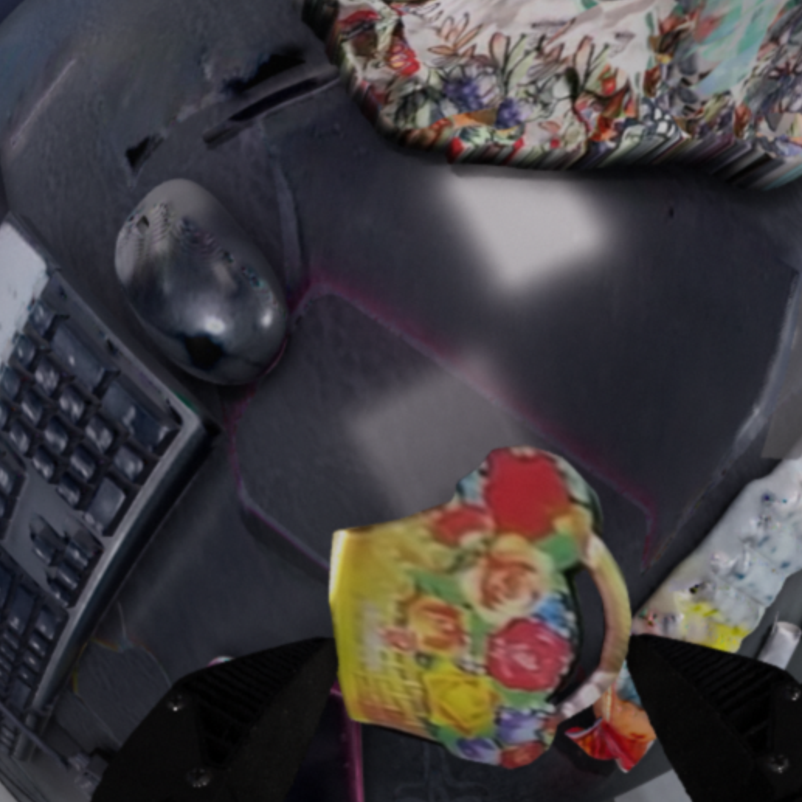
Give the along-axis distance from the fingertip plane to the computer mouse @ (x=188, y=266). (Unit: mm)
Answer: 10 millimetres.
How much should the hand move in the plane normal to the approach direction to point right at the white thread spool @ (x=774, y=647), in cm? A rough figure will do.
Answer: Right by 16 centimetres, down by 6 centimetres.
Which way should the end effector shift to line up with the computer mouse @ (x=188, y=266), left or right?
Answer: Left.
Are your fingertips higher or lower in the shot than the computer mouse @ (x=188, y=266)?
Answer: Lower.
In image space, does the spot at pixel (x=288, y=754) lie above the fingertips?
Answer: No.
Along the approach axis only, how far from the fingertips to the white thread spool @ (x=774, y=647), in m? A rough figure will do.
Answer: 0.04 metres.
